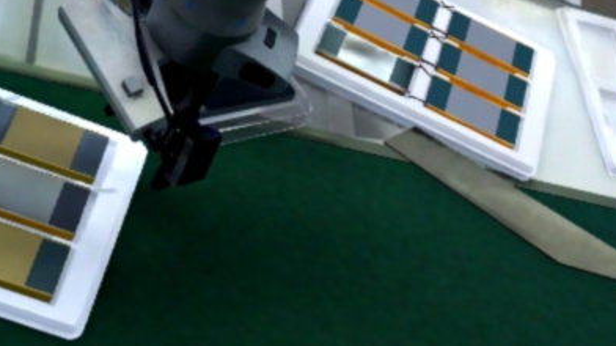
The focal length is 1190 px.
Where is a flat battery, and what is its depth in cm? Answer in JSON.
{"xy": [349, 44], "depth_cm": 144.2}
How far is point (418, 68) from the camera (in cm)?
147.0
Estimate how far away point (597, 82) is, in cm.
162.4
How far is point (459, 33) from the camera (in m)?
1.546
